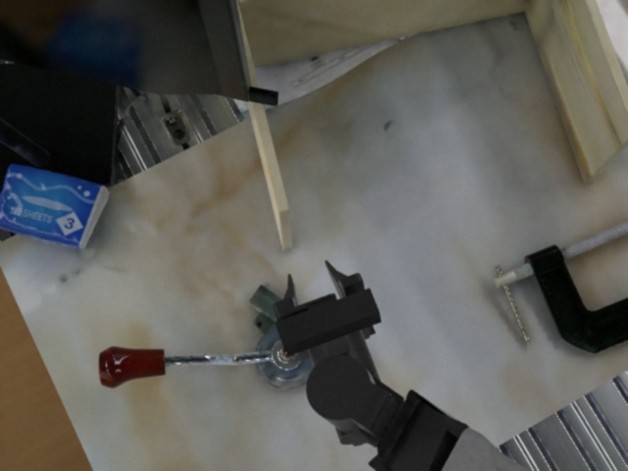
The white paper at pixel column 331, row 68 is how far from the camera? Use a full sentence.
Along the camera's viewing axis, the white paper at pixel column 331, row 68 is 1076 mm out.
Distance from the blue tissue pack at pixel column 47, row 213 to pixel column 20, row 214? Use a full sentence.
Taking depth into account, pixel column 20, row 214 and the blue tissue pack at pixel column 47, row 213 are 32 mm apart.
distance from pixel column 434, row 28 to the white paper at pixel column 331, row 68? Use a full sentence.
As the crow flies, pixel column 434, row 28 to the white paper at pixel column 331, row 68 is 148 mm.
Depth to the blue tissue pack at pixel column 47, row 213, please. Use a full sentence.
The camera is separated from the blue tissue pack at pixel column 47, row 213 by 965 mm.
Report the depth value at pixel column 434, row 28. Use a full sentence.
In camera coordinates, pixel column 434, row 28 has a depth of 1086 mm.
